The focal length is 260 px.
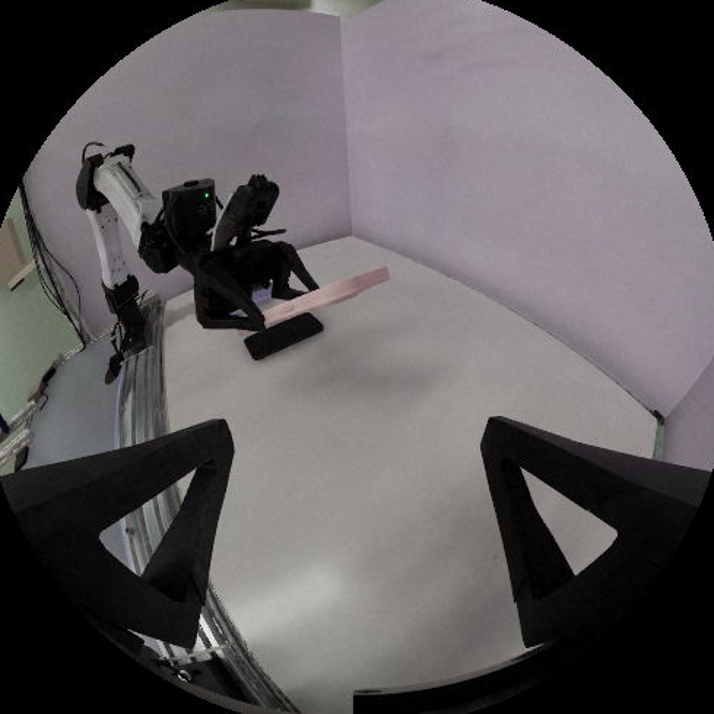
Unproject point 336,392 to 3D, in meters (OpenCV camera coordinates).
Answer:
(-0.030, 0.051, 0.377)

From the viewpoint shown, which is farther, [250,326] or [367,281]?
[250,326]

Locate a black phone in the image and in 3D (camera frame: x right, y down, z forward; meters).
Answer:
(283,335), at (-0.135, -0.041, 0.467)

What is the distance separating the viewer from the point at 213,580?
0.584 ft

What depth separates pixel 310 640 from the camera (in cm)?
13.9

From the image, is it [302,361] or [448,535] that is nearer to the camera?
[448,535]

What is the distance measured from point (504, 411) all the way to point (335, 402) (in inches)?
9.77

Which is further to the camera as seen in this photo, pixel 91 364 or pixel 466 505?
pixel 91 364

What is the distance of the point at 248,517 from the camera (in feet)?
0.79

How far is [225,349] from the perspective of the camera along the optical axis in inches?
18.20

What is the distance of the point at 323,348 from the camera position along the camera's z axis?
45.0 cm

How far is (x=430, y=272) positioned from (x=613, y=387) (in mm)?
537

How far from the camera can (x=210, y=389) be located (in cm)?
38.8

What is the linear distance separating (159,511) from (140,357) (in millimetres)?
380

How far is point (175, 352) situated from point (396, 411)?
468 mm

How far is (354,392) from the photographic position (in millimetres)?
375

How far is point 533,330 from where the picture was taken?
0.46 m

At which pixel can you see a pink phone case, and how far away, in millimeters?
(377, 276), 183 millimeters

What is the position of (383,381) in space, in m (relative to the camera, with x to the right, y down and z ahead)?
(0.039, 0.037, 0.387)
